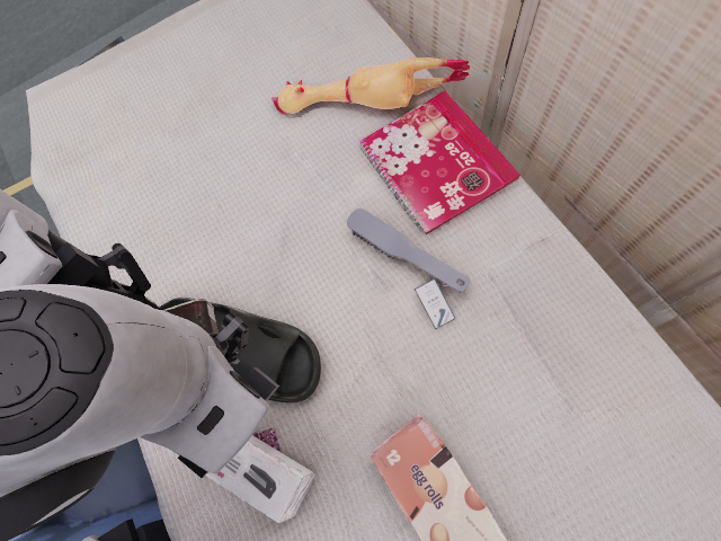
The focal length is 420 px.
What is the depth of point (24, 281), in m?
0.339
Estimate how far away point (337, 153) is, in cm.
74.5
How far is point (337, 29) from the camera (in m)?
0.835
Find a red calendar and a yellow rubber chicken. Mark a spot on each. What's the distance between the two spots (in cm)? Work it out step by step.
Red calendar: pixel (424, 169), depth ≈ 69.7 cm
Yellow rubber chicken: pixel (381, 91), depth ≈ 70.3 cm
Gap in the image plane ≈ 14.9 cm
Depth gap = 70.3 - 69.7 = 0.6 cm
Distance = √(gap in the image plane² + depth gap²) = √(14.9² + 0.6²) = 14.9 cm
